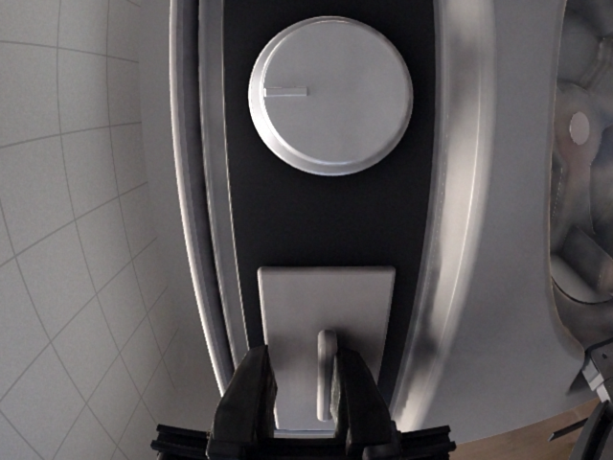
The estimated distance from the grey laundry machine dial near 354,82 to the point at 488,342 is 11.1 cm.
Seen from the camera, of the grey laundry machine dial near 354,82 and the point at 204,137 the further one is the point at 204,137.
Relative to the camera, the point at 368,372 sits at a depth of 10.0 cm.
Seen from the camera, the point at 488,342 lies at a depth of 10.8 cm.
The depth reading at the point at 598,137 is 16.8 cm.
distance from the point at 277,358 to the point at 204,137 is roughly 9.2 cm
